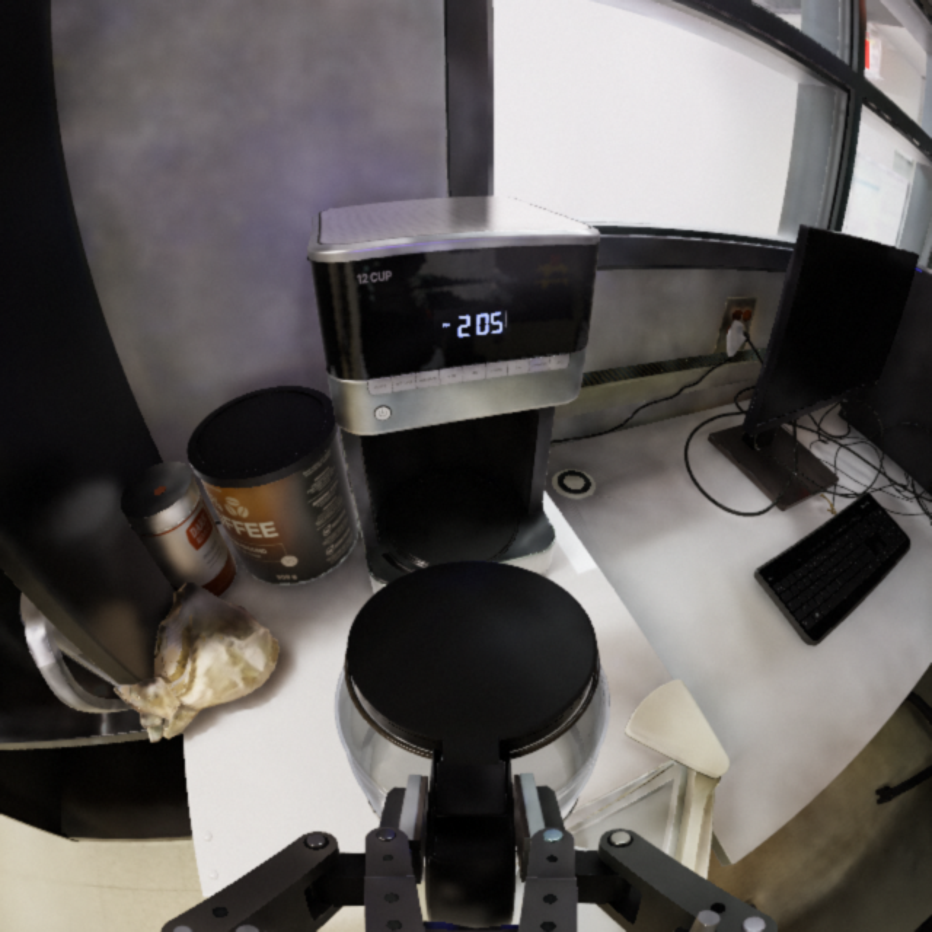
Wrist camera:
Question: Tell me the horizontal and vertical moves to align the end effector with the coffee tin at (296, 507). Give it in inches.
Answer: It needs 6.6 inches left and 4.1 inches up.

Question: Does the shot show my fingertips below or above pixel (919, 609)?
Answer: The fingertips appear below pixel (919, 609) in the shot.

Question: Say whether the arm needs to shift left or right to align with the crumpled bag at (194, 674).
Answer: From what I can see, left.

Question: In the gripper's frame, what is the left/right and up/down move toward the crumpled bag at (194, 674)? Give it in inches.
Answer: The gripper should go 9.7 inches left and 2.0 inches down.

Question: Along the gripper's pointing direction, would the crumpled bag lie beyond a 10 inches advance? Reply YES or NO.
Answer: NO

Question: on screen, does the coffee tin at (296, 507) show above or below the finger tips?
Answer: The coffee tin at (296, 507) appears above the finger tips in the picture.

